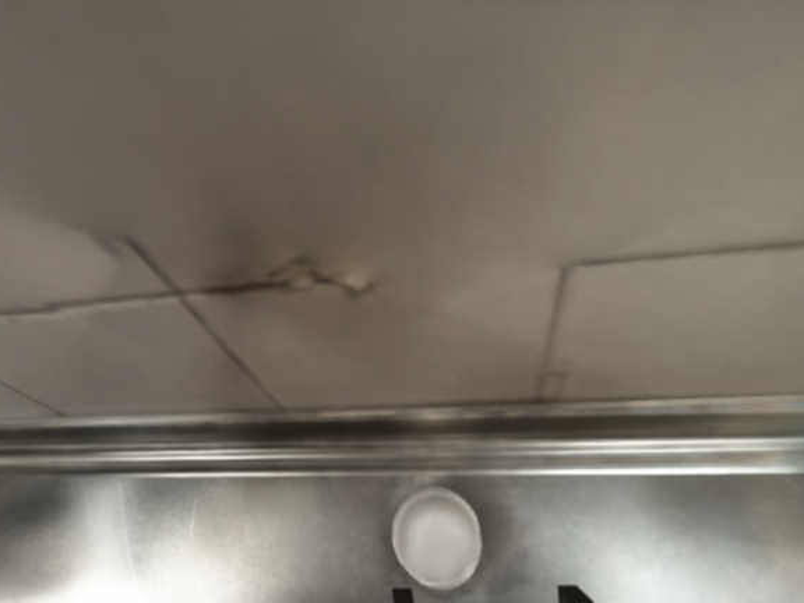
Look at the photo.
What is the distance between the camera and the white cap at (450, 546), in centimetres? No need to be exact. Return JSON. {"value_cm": 27}
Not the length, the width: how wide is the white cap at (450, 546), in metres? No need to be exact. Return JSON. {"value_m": 0.05}
